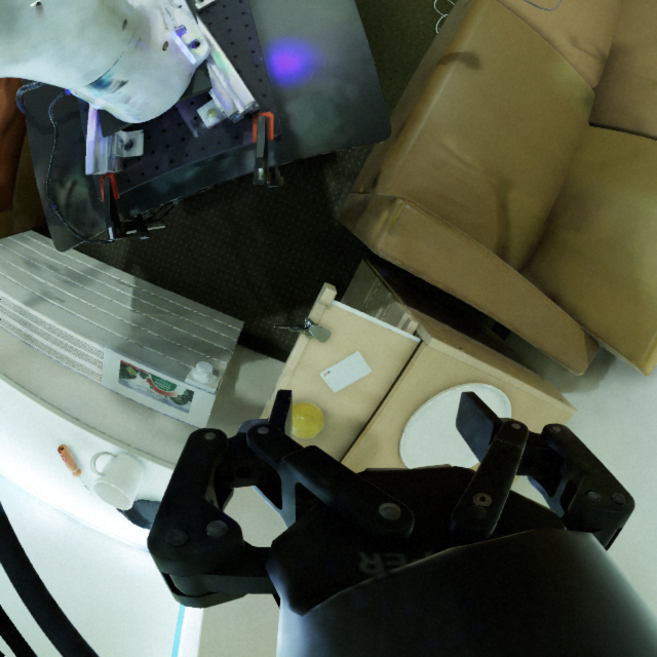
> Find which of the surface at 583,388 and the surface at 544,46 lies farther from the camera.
the surface at 583,388
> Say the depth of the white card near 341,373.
approximately 0.607 m
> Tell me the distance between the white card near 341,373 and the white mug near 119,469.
approximately 0.495 m
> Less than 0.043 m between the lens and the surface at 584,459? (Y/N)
N
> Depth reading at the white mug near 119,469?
approximately 0.512 m
